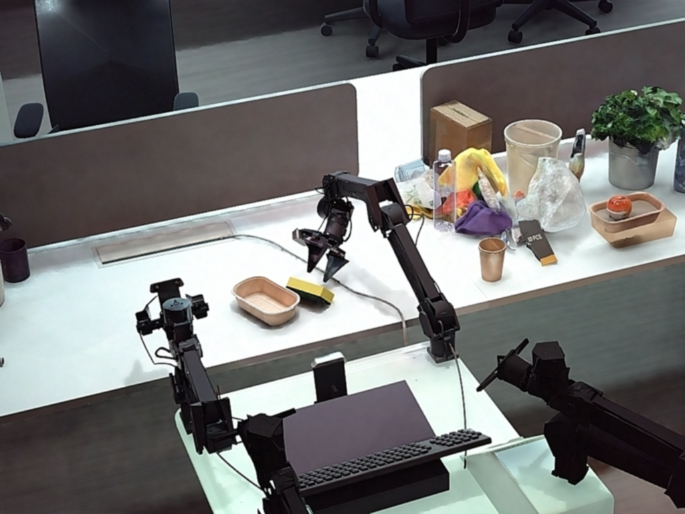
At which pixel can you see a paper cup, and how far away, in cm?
(492, 253), 343.4 cm

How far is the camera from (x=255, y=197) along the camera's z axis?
12.625ft

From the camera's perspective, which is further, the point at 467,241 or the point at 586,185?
the point at 586,185

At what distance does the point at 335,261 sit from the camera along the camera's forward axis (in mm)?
3476

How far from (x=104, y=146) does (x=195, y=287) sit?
18.21 inches

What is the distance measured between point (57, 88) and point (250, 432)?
2768mm

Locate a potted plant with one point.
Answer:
(637, 161)

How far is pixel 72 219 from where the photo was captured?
145.04 inches

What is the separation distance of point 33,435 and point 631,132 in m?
2.050

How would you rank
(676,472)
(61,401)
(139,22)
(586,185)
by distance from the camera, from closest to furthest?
(676,472) < (61,401) < (586,185) < (139,22)

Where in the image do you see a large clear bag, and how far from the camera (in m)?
[567, 200], 3.533 m

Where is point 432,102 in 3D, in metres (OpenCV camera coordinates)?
(0.261, -0.449, 3.892)

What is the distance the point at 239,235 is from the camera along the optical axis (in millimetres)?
3724

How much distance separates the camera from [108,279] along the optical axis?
3.577 metres

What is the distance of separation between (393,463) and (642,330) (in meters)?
2.050

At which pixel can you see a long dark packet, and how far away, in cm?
(539, 248), 357.8 cm

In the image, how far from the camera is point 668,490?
2417mm

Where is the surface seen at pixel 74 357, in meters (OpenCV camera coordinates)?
(-0.654, 0.246, 3.277)

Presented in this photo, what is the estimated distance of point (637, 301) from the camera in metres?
4.714

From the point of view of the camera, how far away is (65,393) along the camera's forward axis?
3.154 meters

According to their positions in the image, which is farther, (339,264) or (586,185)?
(586,185)
